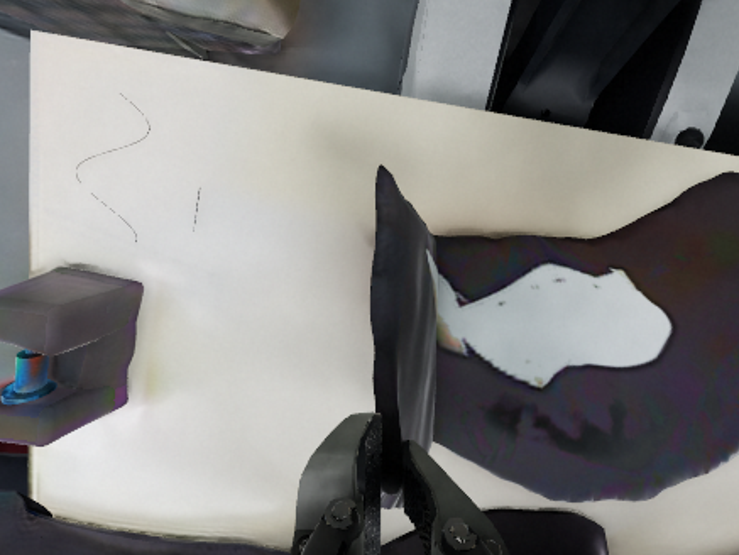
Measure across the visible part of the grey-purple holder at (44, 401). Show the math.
Physical span ≈ 13.7 cm
Edge pixels: (37, 446), (63, 265)
Apparent span = sqrt((63 - 37)^2 + (446 - 265)^2) = 183 px
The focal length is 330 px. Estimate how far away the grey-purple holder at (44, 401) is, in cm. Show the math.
Distance = focal length * physical span / apparent span = 330 * 13.7 / 183 = 24.7 cm
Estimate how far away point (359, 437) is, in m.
0.11
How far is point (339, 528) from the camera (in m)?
0.09
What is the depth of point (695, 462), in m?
0.32
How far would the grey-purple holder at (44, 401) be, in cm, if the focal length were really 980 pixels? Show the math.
Distance = focal length * physical span / apparent span = 980 * 13.7 / 183 = 73.4 cm
